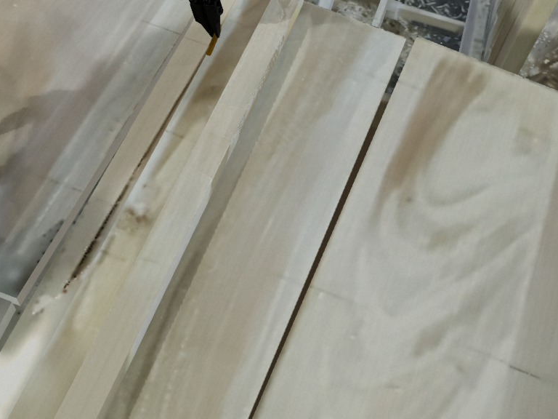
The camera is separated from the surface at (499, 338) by 0.79m.
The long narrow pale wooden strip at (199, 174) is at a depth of 0.82m.
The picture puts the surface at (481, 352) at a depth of 0.78m.
